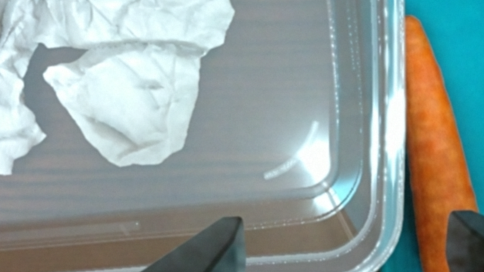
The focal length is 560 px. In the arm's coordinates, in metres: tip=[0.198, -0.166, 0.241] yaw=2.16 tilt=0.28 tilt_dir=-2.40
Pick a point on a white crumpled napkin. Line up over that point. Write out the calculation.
White crumpled napkin: at (161, 12)
Where the gripper would land: (332, 169)
Gap right in the image ~ -0.066 m
Gap up in the image ~ 0.067 m
Image right, in the arm's axes = (cos(yaw), sin(yaw)) = (cos(2.16), sin(2.16)) = (-0.556, 0.831)
Image up, in the arm's axes = (-sin(yaw), cos(yaw)) = (-0.831, -0.556)
Move = gap right * image right + gap up * image up = -0.066 * (-0.556, 0.831) + 0.067 * (-0.831, -0.556) = (-0.019, -0.092) m
Target = tip + move = (0.198, -0.166) + (-0.019, -0.092) = (0.179, -0.258) m
Distance to move = sqrt((-0.019)**2 + (-0.092)**2) = 0.094 m
Lined up already (within 0.02 m)? 0.094 >= 0.02, so no
